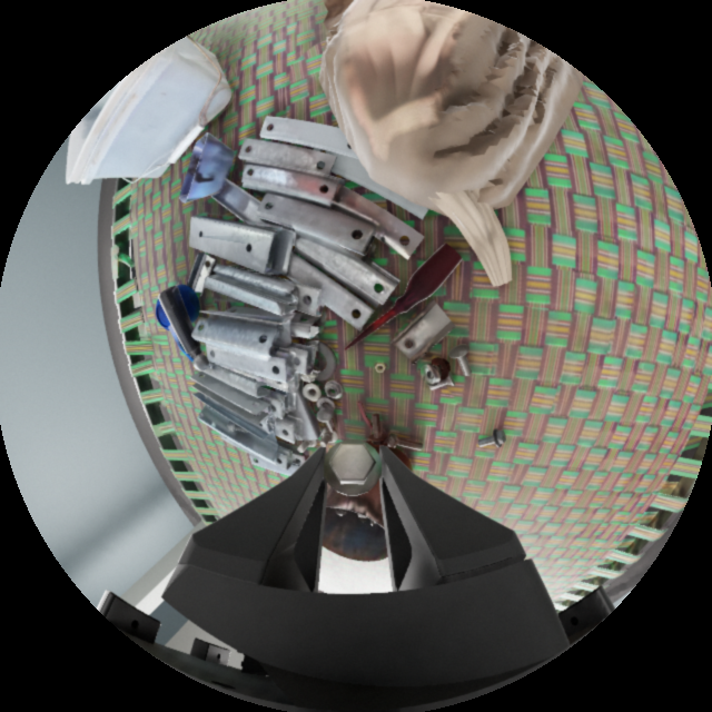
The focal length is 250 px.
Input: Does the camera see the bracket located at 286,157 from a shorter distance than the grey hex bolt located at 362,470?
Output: no
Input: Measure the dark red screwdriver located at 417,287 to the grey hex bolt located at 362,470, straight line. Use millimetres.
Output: approx. 194 millimetres
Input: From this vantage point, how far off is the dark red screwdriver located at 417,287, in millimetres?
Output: approx. 236 millimetres
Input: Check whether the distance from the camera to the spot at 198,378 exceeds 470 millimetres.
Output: no
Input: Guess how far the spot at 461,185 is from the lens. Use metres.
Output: approx. 0.12 metres
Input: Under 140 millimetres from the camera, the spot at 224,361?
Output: no
